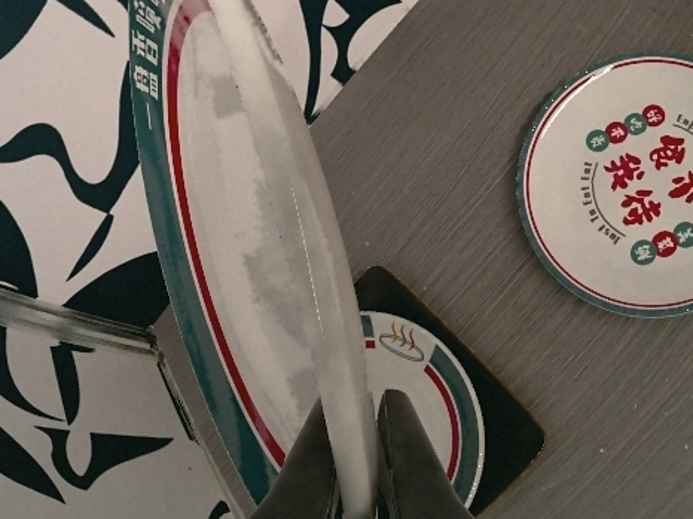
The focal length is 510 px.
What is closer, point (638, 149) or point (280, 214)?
point (280, 214)

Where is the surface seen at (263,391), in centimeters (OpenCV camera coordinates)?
(-3.1, 5.1, 19.1)

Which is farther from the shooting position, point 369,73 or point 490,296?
point 369,73

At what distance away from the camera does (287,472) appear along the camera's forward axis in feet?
0.234

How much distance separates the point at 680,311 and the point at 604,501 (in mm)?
137

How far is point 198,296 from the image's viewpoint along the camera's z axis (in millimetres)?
229

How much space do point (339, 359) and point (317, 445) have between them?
25 mm

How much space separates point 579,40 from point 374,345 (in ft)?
1.023

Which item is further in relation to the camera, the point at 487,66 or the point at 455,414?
the point at 487,66

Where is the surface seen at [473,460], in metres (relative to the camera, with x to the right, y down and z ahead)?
(0.084, 0.137, 0.323)

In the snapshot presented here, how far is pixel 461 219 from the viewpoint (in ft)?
1.342

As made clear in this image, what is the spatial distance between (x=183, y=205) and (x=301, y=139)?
167 mm

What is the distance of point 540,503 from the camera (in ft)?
1.036

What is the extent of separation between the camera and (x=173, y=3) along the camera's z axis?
0.140 metres

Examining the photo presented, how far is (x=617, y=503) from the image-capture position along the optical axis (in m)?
0.286

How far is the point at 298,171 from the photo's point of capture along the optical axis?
2.36 inches

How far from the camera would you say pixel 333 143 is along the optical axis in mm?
512
